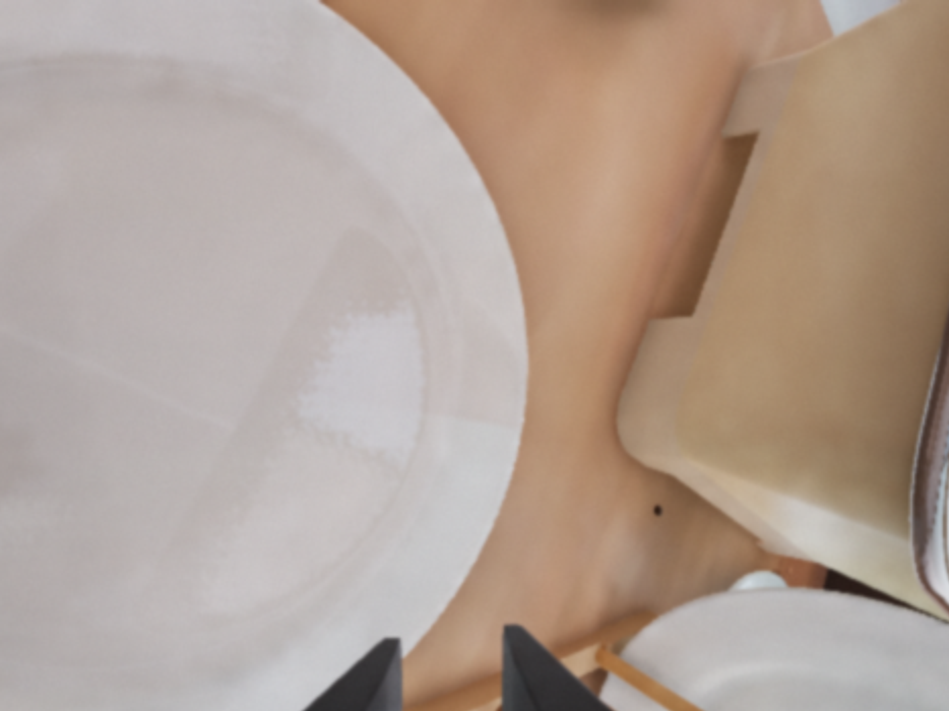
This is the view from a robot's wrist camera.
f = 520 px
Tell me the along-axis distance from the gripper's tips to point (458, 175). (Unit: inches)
5.5 in
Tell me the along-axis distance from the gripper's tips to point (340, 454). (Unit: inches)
4.7 in
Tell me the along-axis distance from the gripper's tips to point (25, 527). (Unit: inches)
2.6 in
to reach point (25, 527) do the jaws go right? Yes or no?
no
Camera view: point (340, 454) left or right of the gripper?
left
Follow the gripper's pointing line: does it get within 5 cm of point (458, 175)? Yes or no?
no
